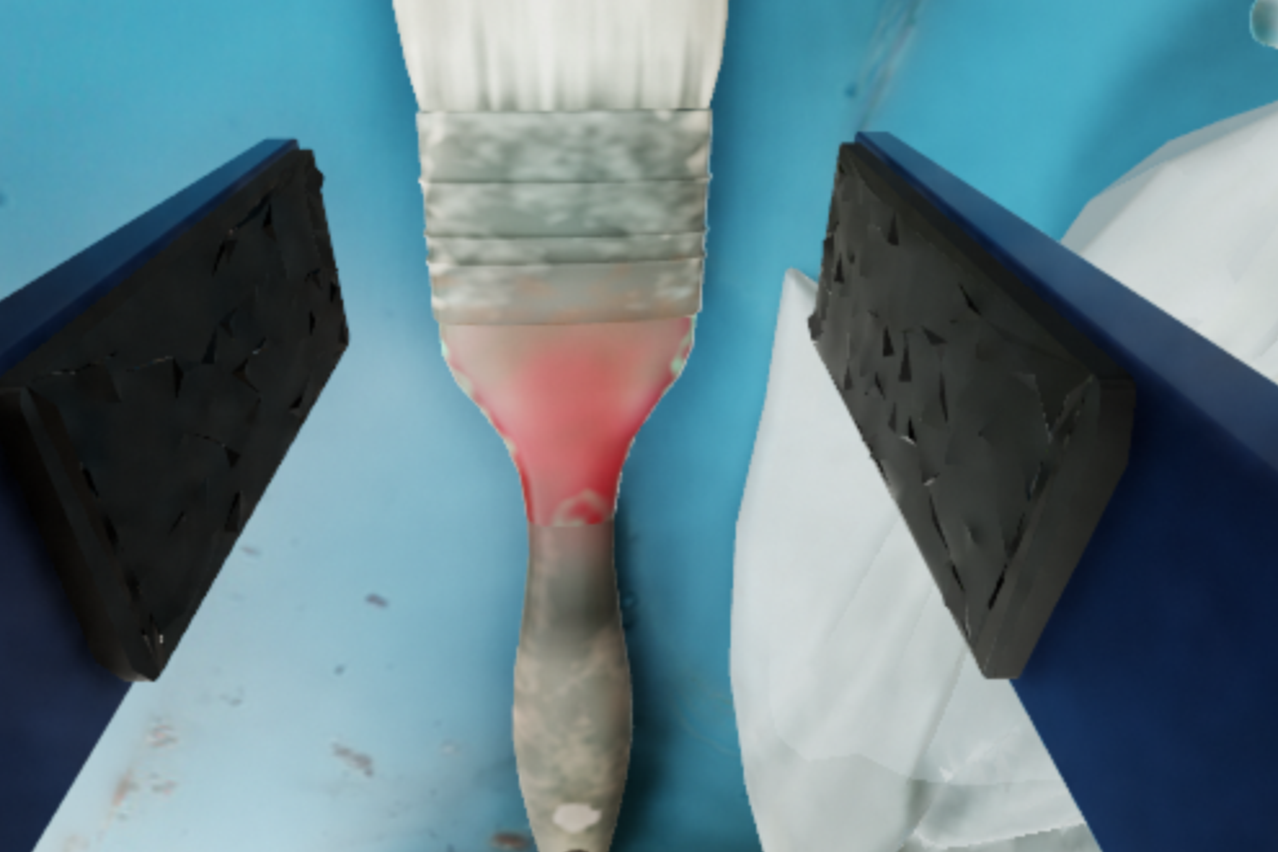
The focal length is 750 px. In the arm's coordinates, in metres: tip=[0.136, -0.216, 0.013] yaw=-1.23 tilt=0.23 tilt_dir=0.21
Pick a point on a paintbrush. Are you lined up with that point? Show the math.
Paintbrush: pixel (587, 249)
Where the gripper would land: (576, 224)
Gap right in the image ≈ 0.002 m
Gap up in the image ≈ -0.004 m
Image right, in the arm's axes = (cos(yaw), sin(yaw)) = (cos(-1.23), sin(-1.23)) = (0.334, -0.942)
Image up, in the arm's axes = (-sin(yaw), cos(yaw)) = (0.942, 0.334)
Move = gap right · image right + gap up · image up = 0.002 · (0.334, -0.942) + (-0.004) · (0.942, 0.334) = (-0.003, -0.003) m
New position = tip + move = (0.136, -0.216) + (-0.003, -0.003) = (0.133, -0.219) m
Length of the move = √((-0.003)² + (-0.003)²) = 0.004 m
Lined up (within 0.02 m)? 0.004 < 0.02, so yes
